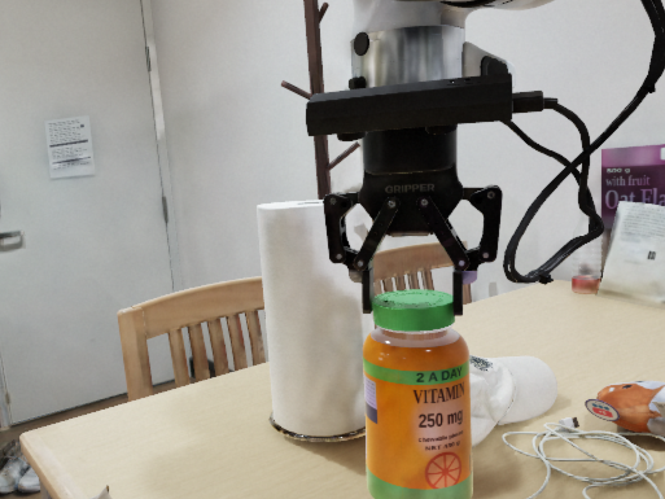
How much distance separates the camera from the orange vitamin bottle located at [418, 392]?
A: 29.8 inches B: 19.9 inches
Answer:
B: 19.9 inches
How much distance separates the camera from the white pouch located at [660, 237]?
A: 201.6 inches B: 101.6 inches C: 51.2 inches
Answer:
C: 51.2 inches
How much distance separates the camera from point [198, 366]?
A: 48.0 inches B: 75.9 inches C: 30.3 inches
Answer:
A: 48.0 inches
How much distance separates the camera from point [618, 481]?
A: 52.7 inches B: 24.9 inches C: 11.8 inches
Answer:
B: 24.9 inches
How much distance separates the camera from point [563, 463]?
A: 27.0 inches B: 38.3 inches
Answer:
A: 27.0 inches
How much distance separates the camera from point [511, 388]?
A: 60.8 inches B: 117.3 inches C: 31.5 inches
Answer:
C: 31.5 inches
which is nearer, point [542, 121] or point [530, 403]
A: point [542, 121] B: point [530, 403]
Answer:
B: point [530, 403]
